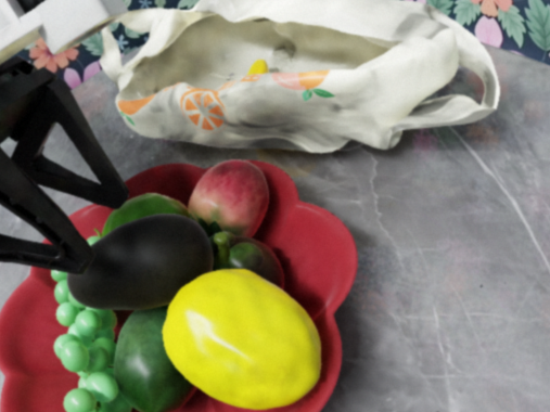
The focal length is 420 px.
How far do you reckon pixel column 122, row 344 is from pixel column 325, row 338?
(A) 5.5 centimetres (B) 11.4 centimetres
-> B
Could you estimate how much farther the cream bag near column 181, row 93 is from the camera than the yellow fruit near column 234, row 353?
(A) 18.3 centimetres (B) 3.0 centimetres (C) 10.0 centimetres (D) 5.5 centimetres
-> A
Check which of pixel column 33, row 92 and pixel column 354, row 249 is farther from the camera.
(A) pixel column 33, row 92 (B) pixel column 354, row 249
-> B
